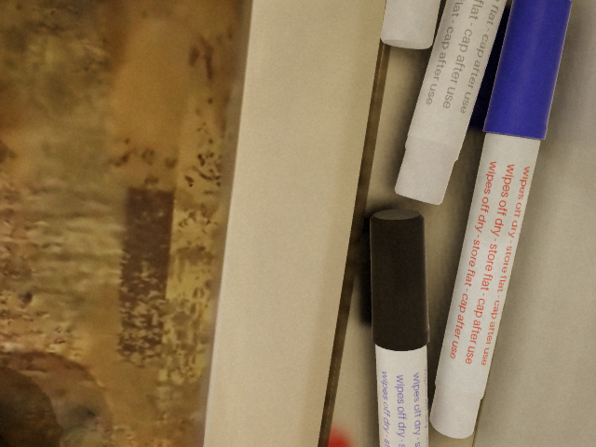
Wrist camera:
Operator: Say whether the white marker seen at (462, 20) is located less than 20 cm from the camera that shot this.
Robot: Yes
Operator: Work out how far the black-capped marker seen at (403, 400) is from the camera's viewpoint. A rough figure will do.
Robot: 17 cm
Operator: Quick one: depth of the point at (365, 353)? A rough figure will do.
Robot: 18 cm
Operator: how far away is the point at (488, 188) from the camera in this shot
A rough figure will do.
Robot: 16 cm
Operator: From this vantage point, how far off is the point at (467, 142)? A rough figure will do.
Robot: 17 cm
